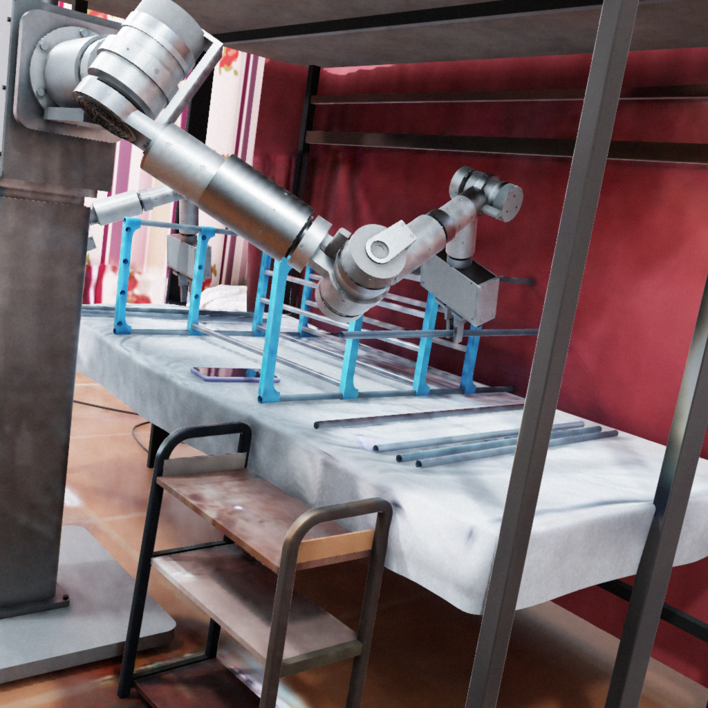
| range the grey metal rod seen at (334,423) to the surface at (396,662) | 51 cm |
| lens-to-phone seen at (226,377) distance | 154 cm |
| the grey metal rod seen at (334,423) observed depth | 133 cm |
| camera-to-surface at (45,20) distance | 117 cm |
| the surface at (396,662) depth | 153 cm |
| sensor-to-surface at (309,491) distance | 124 cm |
